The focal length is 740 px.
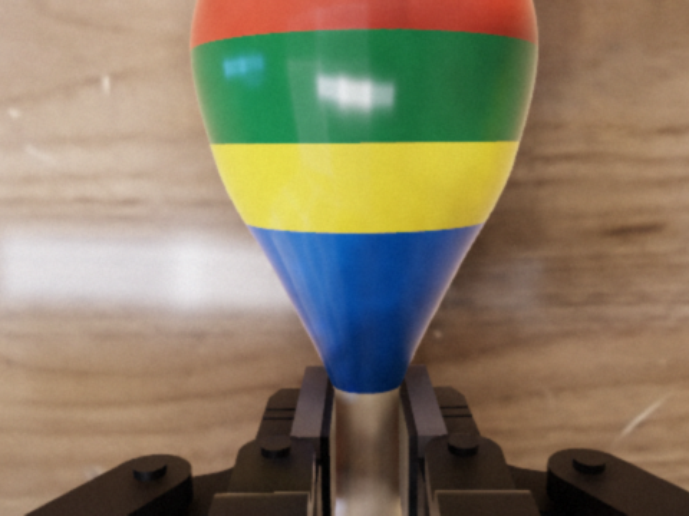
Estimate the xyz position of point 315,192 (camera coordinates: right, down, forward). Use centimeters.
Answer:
(-0.5, -1.0, 11.5)

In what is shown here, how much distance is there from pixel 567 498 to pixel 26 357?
13.3 cm

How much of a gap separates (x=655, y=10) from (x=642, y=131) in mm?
26

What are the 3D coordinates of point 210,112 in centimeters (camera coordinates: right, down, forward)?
(-2.2, -2.4, 12.3)

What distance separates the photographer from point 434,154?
0.11m

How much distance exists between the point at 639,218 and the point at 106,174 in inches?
4.89

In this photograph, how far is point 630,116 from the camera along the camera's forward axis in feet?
0.55

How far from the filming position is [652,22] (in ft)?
0.54

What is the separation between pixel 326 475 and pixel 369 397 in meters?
0.02

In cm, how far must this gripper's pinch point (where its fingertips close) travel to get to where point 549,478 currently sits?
5.2

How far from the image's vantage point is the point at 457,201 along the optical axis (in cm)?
11.9

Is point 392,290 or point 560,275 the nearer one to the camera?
point 392,290

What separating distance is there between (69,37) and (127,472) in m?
0.10

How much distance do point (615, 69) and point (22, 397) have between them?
16.0cm

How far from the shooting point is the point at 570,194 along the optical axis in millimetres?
172

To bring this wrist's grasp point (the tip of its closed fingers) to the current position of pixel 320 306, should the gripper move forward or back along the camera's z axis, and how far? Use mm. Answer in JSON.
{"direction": "back", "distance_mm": 25}

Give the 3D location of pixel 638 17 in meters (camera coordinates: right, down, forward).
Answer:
(0.065, -0.053, 0.163)

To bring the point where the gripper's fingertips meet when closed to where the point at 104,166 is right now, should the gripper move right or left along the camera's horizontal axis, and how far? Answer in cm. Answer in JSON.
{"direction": "left", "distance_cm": 6.0}

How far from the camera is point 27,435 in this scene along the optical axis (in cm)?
18.5

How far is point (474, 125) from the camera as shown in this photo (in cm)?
11.4

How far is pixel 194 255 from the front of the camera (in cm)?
17.5

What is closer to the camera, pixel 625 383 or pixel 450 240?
pixel 450 240

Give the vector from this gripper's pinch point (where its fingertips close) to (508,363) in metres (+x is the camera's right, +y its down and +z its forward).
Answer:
(0.036, -0.008, 0.026)

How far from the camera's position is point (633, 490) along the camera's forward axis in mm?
103

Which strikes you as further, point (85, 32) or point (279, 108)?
point (85, 32)
